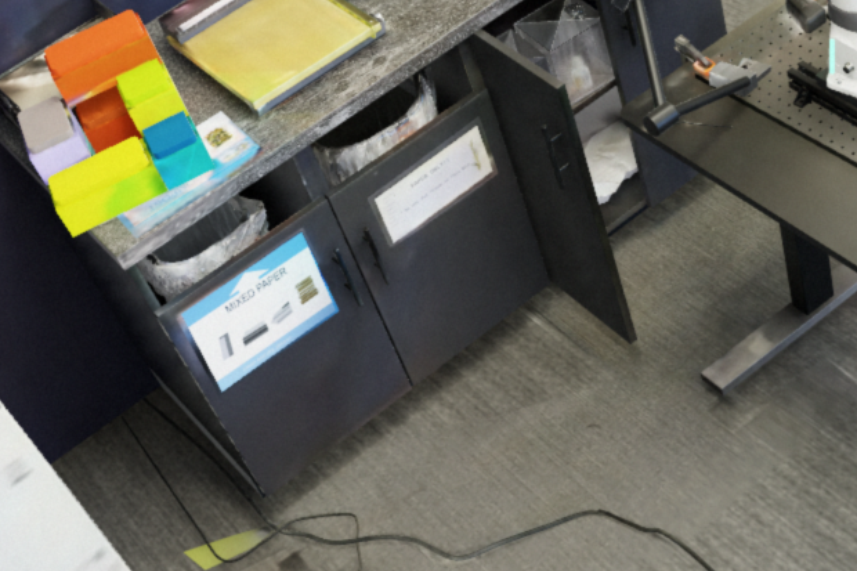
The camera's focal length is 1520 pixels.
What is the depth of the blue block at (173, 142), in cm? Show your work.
Real span: about 12.3 cm
Opposite edges: (163, 120), (191, 179)
Apparent span = sqrt((191 - 163)^2 + (179 - 120)^2) = 65 px
Distance from the camera = focal length * real span / apparent span = 1520 * 12.3 / 65 = 287.6 cm
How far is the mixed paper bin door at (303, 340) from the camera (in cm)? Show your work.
Real span: about 40.0 cm
Opposite edges: (206, 400), (371, 299)
Apparent span = sqrt((371 - 206)^2 + (400 - 299)^2) = 193 px
Distance from the camera = focal length * real span / apparent span = 1520 * 40.0 / 193 = 315.0 cm
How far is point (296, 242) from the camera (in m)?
2.964
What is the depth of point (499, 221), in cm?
328.1
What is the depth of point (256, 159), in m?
2.800
